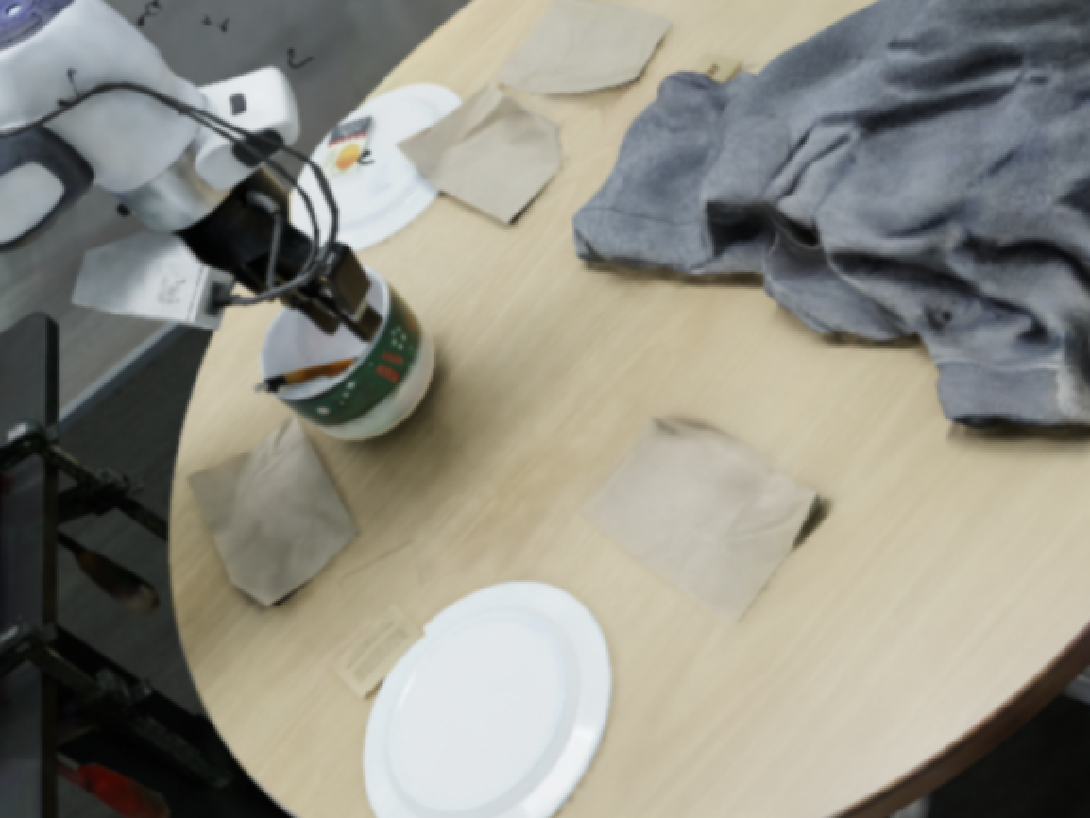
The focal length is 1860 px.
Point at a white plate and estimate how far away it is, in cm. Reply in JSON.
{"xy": [439, 773], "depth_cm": 118.1}
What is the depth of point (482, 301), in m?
1.464
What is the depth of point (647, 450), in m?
1.276
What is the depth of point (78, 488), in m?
1.555
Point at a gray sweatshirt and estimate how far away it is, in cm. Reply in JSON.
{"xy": [936, 169], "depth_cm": 115.5}
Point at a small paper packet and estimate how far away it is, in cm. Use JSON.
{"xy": [369, 671], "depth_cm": 127.8}
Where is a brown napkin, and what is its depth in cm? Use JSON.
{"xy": [684, 531], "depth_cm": 121.5}
